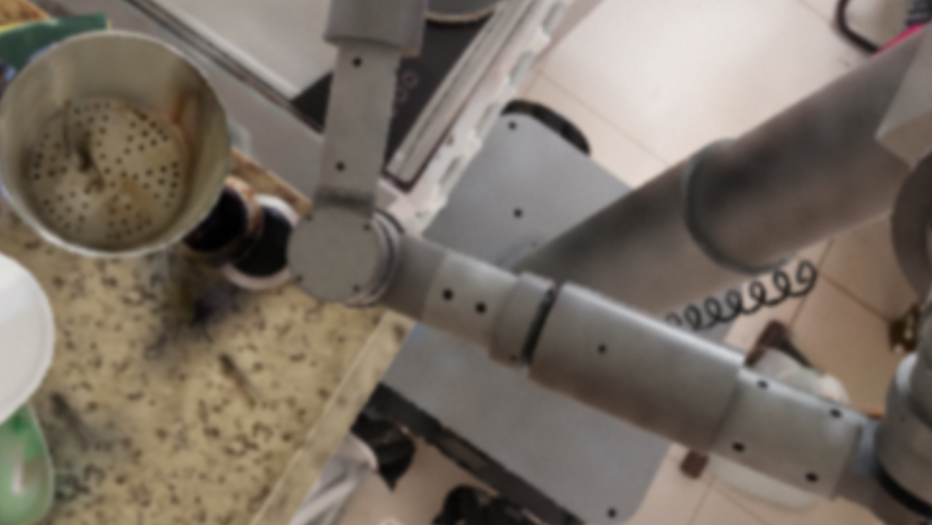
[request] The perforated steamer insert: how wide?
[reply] 0.132 metres.
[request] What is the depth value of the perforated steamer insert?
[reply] 1.065 metres.
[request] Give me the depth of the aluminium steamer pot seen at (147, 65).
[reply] 1.049 metres.
